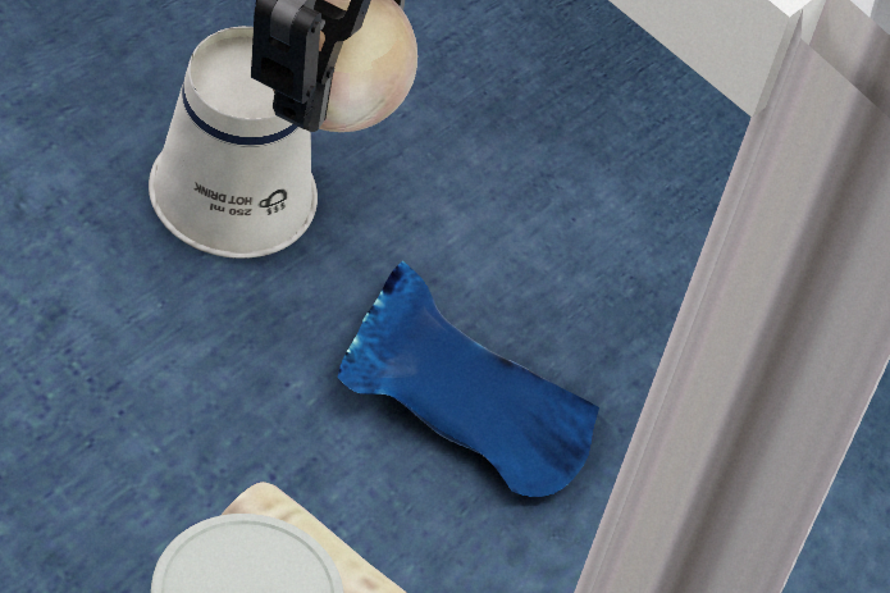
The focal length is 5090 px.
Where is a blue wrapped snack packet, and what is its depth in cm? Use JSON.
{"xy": [387, 356], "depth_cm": 220.1}
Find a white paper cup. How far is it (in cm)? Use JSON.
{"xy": [237, 142], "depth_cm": 220.3}
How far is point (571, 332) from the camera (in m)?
2.243
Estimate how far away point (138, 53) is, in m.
2.322
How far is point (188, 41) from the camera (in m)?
2.328
